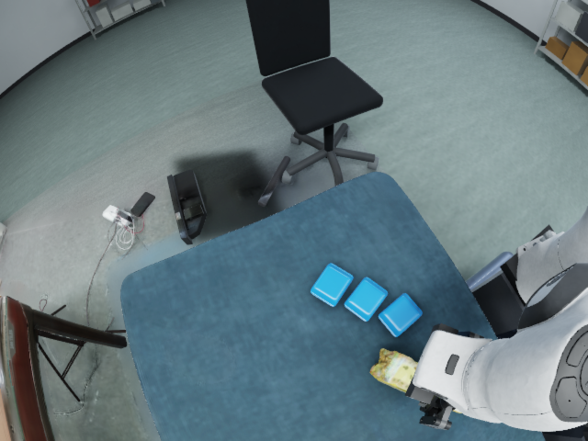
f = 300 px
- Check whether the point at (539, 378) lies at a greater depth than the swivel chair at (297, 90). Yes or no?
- No.
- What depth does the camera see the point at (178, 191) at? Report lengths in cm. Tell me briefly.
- It's about 161.1cm away.
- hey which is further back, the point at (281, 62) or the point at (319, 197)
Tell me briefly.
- The point at (281, 62), it's more distant.
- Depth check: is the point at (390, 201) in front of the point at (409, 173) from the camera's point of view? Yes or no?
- Yes.
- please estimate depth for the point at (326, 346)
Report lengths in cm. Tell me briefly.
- Around 53.0cm.
